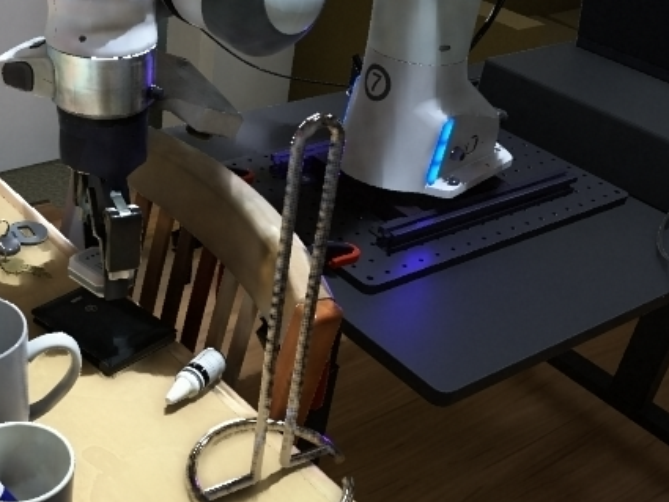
Q1. How far back from the lens is pixel (284,439) (cm)?
A1. 72.4 centimetres

Q2. How far back from the lens is pixel (484,164) (cm)?
A2. 114.3 centimetres

Q3. How far back from the lens is pixel (509,44) (cm)?
A3. 217.6 centimetres

Q4. How far back from the lens is pixel (501,384) (cm)?
A4. 219.3 centimetres

Q5. How far back from the lens is pixel (633,11) (cm)?
A5. 140.1 centimetres

